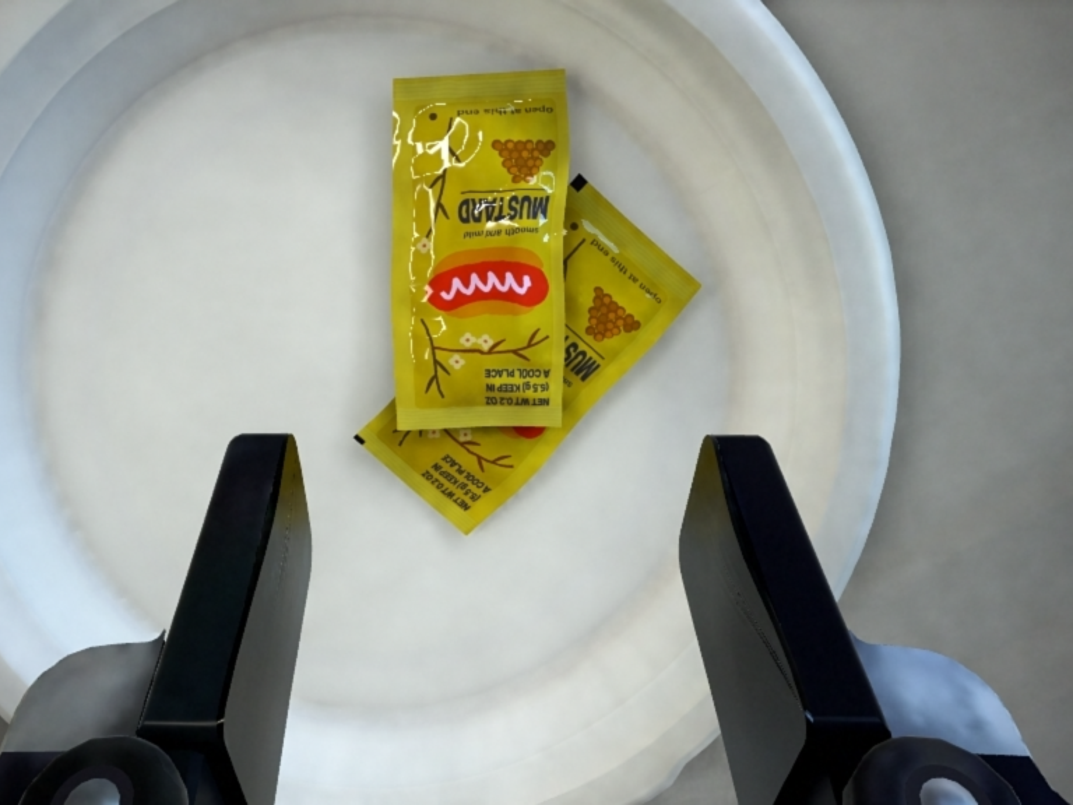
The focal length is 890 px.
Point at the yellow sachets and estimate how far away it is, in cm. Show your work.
Position in the image: (447, 165)
Edges: (478, 426), (481, 74)
Size in the image = sqrt((481 - 478)^2 + (426 - 74)^2) = 352 px
Real size: about 7.7 cm
Distance = focal length * real size / size in the image = 890 * 7.7 / 352 = 19.5 cm
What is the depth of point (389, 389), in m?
0.210
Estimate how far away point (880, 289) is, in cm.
18.5
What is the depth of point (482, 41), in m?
0.196
